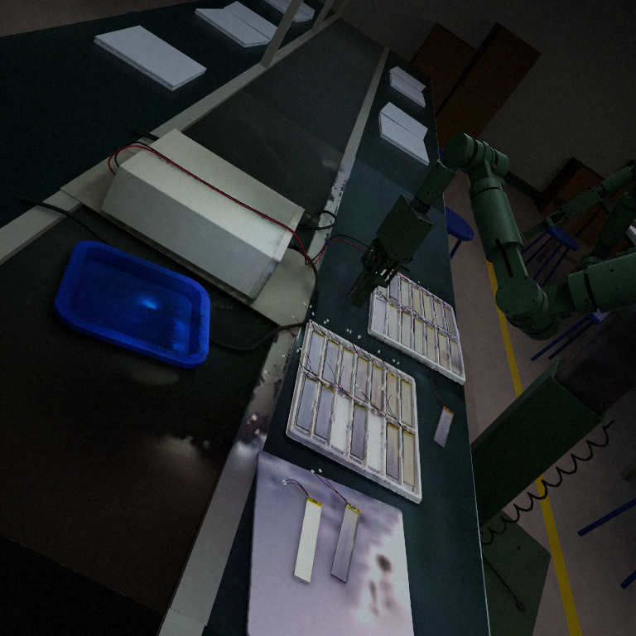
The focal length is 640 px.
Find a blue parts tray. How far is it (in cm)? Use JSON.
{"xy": [114, 290], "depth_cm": 102.4}
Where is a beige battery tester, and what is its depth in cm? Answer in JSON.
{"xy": [222, 235], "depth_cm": 112.2}
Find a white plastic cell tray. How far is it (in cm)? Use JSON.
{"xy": [378, 300], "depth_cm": 145.2}
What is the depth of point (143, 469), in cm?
79.7
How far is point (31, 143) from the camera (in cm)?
119.7
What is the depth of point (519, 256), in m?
1.027
